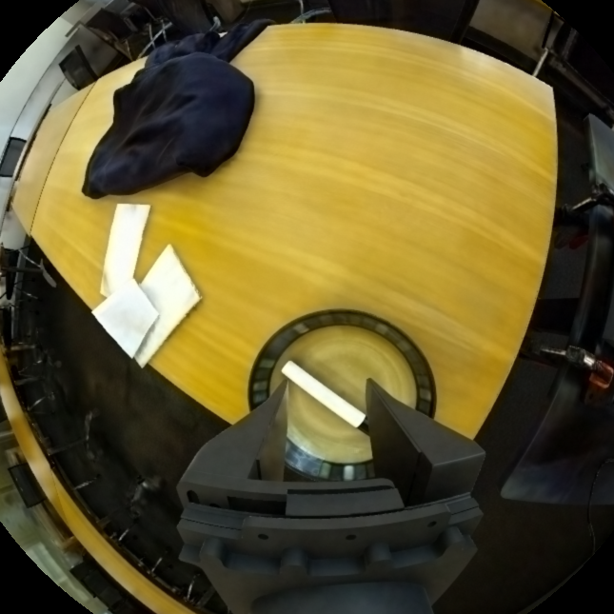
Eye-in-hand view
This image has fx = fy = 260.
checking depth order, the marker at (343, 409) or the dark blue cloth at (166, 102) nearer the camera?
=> The marker
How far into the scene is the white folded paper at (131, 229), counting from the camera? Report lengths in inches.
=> Approximately 15.8 in
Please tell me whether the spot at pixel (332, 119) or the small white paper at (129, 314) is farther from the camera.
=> The small white paper at (129, 314)
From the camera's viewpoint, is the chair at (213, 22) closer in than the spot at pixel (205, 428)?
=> Yes
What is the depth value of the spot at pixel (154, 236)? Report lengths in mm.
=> Approximately 393 mm
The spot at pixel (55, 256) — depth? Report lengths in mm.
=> Approximately 532 mm
